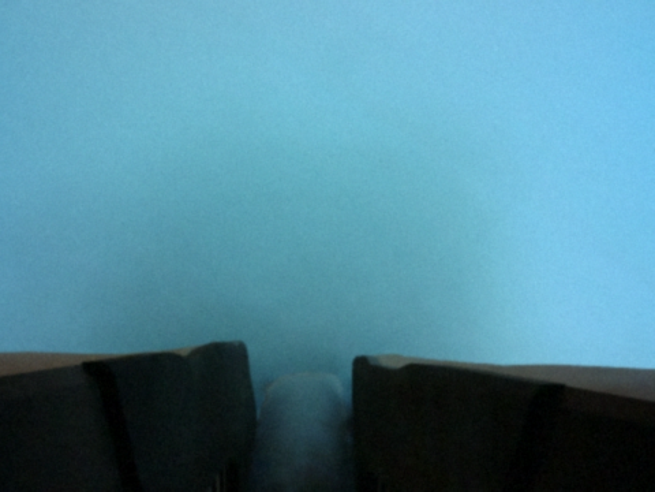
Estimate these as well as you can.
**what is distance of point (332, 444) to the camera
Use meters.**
approx. 0.086 m

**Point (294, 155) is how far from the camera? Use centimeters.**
approx. 12.7 cm

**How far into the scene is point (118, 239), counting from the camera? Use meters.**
approx. 0.120 m

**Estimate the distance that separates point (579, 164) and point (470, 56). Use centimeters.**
approx. 2.5 cm

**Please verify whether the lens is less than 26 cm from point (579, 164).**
yes

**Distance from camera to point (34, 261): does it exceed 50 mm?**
yes

